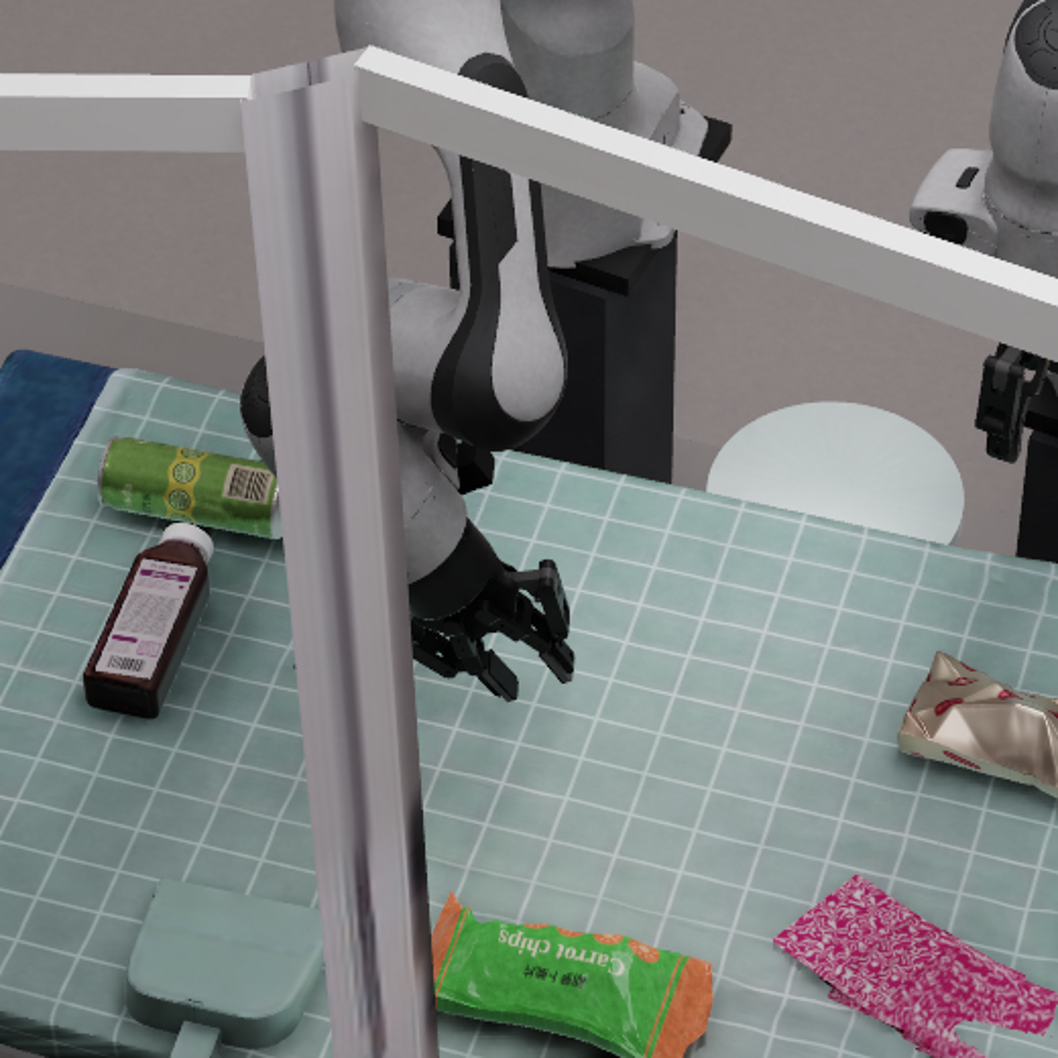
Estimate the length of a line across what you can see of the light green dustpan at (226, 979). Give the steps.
Real size ~ 12.7 cm
Edges: (130, 960), (311, 996)
Size in the image = sqrt((311 - 130)**2 + (996 - 960)**2) = 185 px
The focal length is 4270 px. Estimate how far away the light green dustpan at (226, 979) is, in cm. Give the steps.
Distance from the camera = focal length * real size / size in the image = 4270 * 12.7 / 185 = 293.1 cm
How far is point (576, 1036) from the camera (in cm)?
290.1
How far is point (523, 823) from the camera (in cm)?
305.1
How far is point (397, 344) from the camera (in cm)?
285.9
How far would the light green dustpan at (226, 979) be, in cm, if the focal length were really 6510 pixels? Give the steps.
Distance from the camera = focal length * real size / size in the image = 6510 * 12.7 / 185 = 446.9 cm
